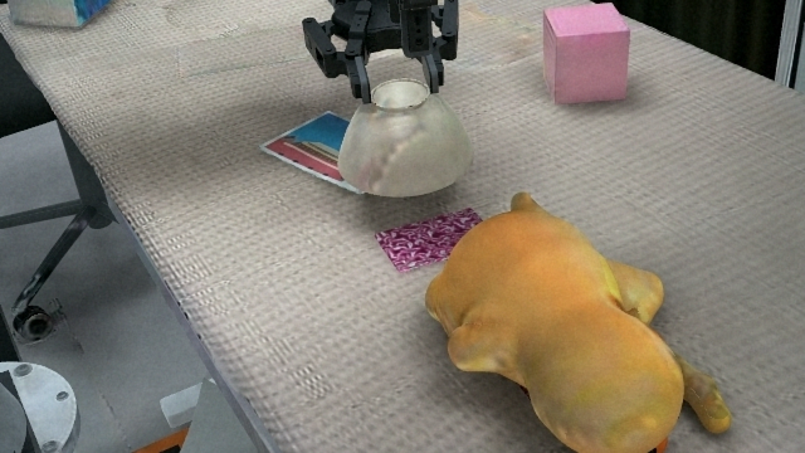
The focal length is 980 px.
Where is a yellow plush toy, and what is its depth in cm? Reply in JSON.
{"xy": [590, 346], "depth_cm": 54.4}
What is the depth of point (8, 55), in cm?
179.0
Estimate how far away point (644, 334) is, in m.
0.55
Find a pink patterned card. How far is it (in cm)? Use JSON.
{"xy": [409, 243], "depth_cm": 78.2}
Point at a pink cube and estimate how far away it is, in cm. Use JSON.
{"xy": [596, 71], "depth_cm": 94.1}
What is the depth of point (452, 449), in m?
0.60
